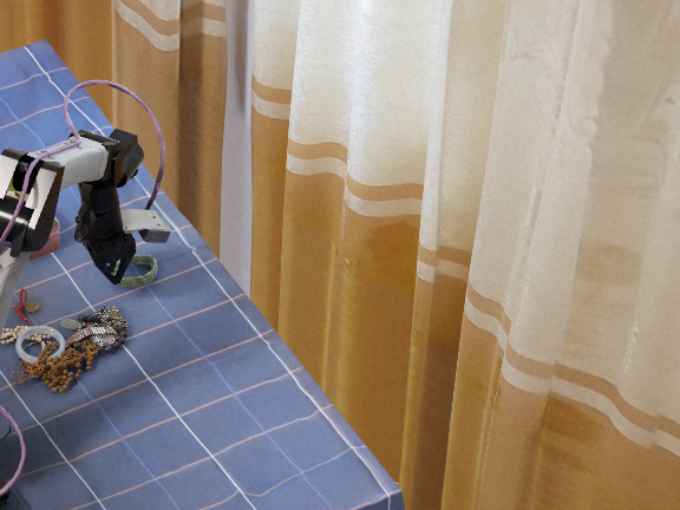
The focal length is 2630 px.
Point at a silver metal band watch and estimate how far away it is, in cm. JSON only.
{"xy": [108, 338], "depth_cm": 405.4}
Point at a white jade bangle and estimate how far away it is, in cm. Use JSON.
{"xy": [20, 339], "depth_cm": 402.9}
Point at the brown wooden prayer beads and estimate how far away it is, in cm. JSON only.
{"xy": [79, 357], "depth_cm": 401.0}
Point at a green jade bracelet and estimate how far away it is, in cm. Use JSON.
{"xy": [130, 281], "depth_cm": 414.1}
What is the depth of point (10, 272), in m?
3.71
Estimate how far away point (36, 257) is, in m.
4.20
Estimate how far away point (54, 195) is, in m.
3.71
